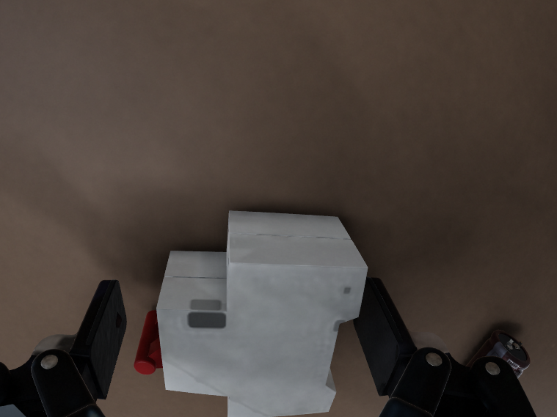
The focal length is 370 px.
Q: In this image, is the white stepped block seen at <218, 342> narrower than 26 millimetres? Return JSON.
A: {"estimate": false}
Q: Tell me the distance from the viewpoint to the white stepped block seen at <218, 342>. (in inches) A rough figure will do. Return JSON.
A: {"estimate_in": 5}
